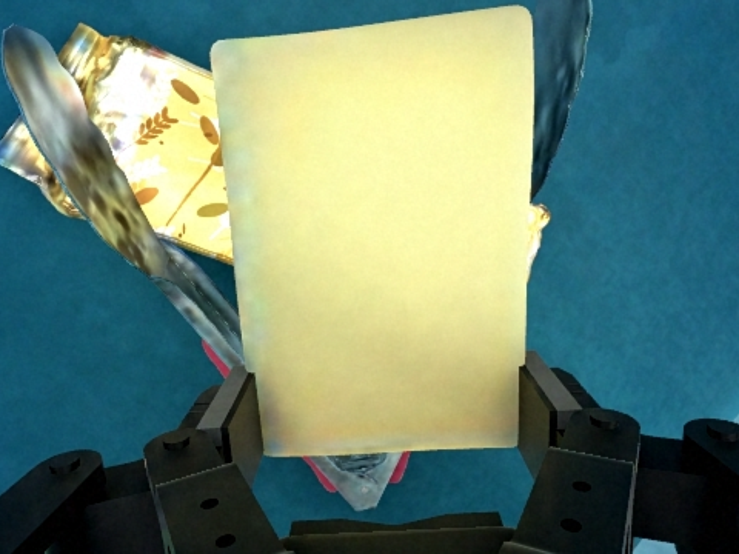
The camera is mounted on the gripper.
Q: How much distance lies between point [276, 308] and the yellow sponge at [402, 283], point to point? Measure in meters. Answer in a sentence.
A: The distance separating point [276, 308] and the yellow sponge at [402, 283] is roughly 0.031 m.
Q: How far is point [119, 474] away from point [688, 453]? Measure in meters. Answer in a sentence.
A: The distance separating point [119, 474] and point [688, 453] is roughly 0.103 m.
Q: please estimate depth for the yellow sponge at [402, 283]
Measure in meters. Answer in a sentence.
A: Seen from the camera, the yellow sponge at [402, 283] lies at a depth of 0.132 m.
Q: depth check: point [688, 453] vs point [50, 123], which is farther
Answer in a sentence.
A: For point [688, 453] versus point [50, 123], the deeper object is point [50, 123].
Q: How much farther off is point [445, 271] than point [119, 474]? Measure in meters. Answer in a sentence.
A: Behind point [119, 474], at a greater camera distance, sits point [445, 271], by 0.024 m.
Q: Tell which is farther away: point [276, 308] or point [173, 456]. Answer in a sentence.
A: Out of point [276, 308] and point [173, 456], the one further from the camera is point [276, 308].
